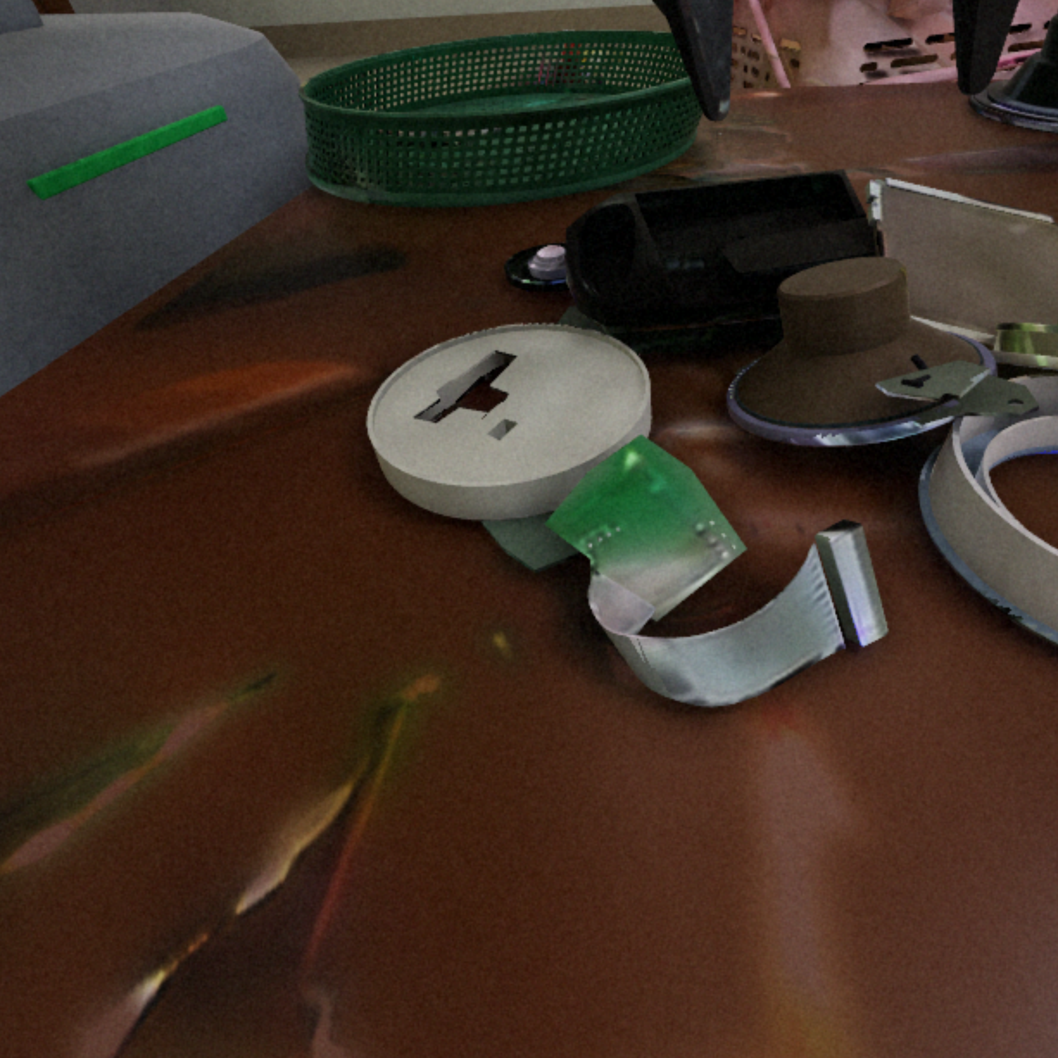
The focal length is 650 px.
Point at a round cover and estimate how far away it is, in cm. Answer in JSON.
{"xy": [554, 420], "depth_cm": 17.9}
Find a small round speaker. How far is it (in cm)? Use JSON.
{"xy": [843, 313], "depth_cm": 16.2}
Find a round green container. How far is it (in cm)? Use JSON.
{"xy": [529, 144], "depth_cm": 33.4}
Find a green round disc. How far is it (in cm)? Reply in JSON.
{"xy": [1046, 347], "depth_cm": 17.0}
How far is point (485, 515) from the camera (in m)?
0.163
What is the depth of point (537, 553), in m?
0.156
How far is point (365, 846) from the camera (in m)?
0.111
